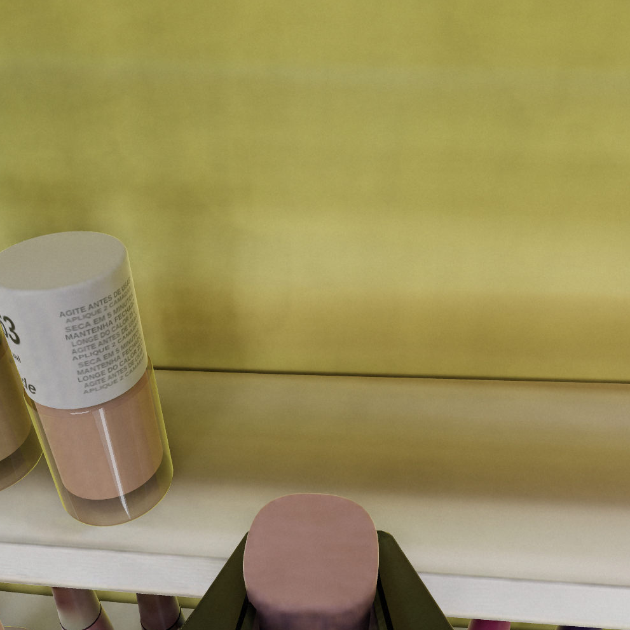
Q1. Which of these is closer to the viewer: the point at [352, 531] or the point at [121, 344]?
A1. point at [352, 531]

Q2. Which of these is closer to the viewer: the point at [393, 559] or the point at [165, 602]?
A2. point at [393, 559]

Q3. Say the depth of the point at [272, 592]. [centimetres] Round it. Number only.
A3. 7

